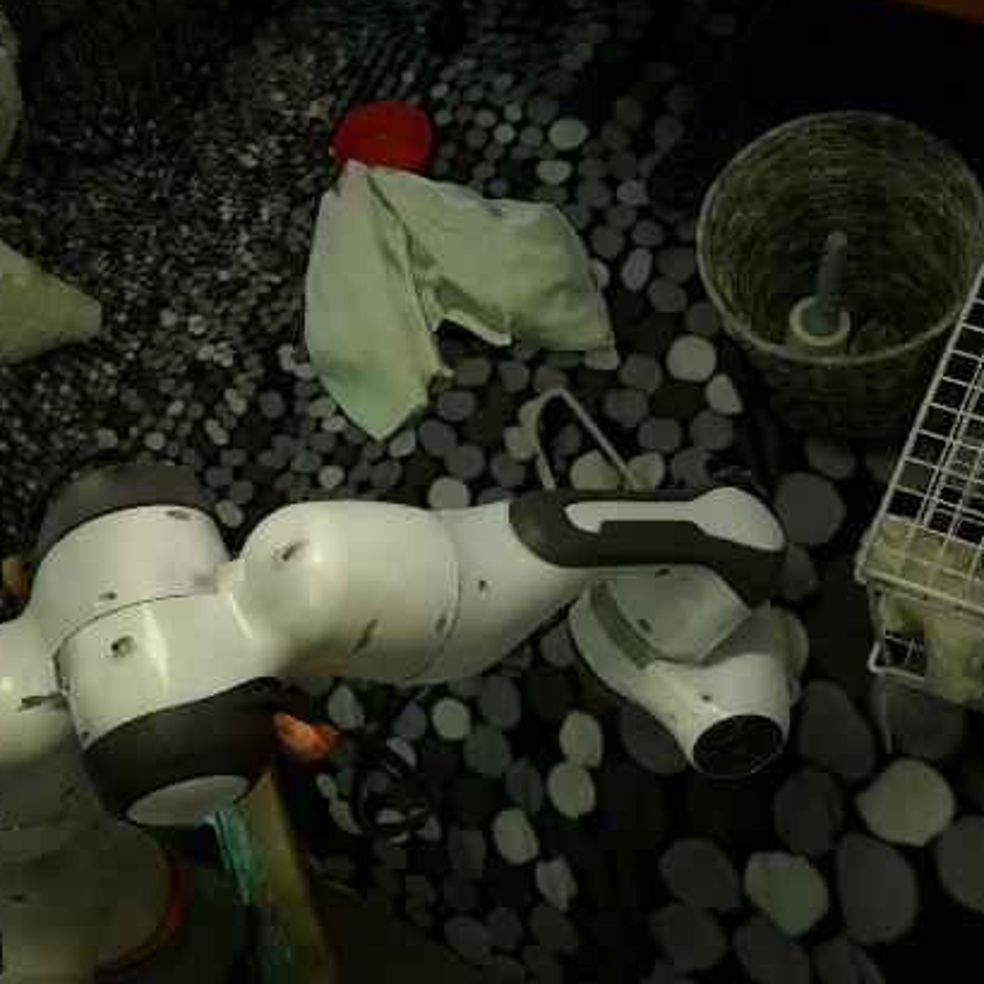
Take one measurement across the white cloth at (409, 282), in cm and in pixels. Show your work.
Real span ≈ 32.1 cm
Opposite edges: (305, 328), (563, 217)
Span in the image = √((563 − 305)² + (328 − 217)²) = 281 px
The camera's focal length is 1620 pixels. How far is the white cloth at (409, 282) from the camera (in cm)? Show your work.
Depth = focal length × real span / span in the image = 1620 × 32.1 / 281 = 185.1 cm
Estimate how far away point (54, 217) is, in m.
2.010
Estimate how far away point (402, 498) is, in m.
1.720
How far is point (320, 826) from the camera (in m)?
1.743
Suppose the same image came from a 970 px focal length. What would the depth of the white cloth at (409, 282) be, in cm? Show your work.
Depth = focal length × real span / span in the image = 970 × 32.1 / 281 = 110.8 cm
